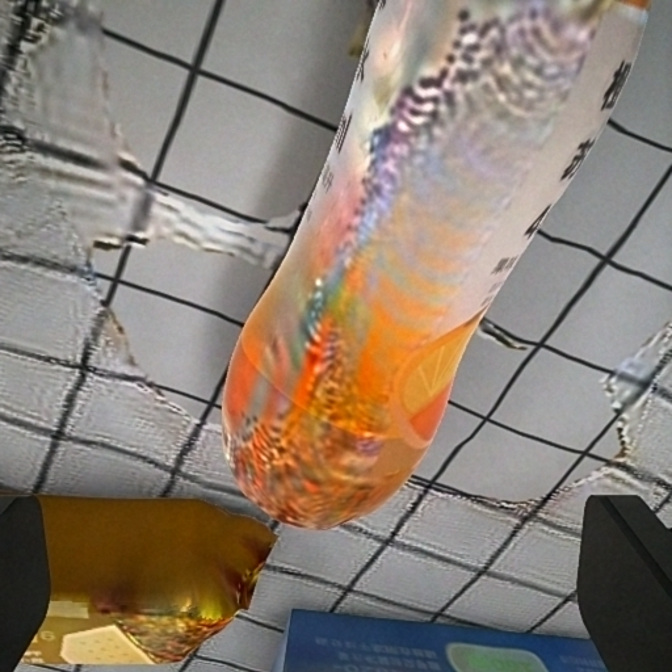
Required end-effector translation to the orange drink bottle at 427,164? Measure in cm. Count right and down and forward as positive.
(+2.3, -5.7, +4.8)

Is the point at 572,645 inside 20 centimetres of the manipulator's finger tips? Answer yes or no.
no

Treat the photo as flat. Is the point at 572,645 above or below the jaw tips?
below

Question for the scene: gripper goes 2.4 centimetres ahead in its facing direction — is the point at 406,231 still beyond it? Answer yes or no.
yes

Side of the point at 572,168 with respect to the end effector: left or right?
right

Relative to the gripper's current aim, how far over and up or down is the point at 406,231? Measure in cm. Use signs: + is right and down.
(+1.9, -4.3)

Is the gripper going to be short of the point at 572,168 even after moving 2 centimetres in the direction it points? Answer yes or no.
yes

